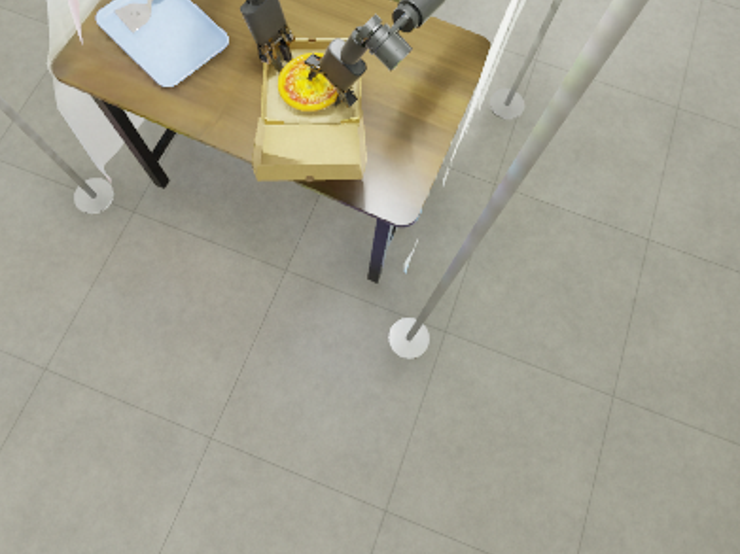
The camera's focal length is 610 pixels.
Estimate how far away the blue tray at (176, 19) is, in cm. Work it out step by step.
Real size ≈ 22.4 cm
Edges: (133, 58), (191, 0)
Size in pixels = √((191 - 133)² + (58 - 0)²) = 82 px
Distance from the camera = focal length × real size / size in pixels = 610 × 22.4 / 82 = 166.6 cm
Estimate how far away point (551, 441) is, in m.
1.988
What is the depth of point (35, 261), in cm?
212.8
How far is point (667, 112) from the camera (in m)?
2.445
